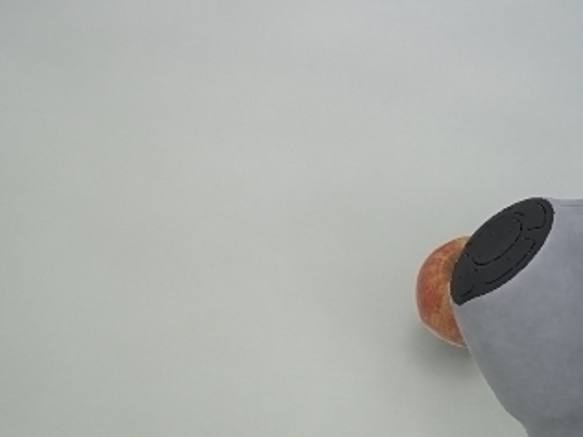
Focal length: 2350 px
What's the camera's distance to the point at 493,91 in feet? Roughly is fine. About 6 ft
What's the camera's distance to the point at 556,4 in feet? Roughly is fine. About 6 ft
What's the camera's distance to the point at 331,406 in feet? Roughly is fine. About 5 ft
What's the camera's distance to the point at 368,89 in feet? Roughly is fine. About 6 ft
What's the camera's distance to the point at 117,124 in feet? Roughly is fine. About 6 ft
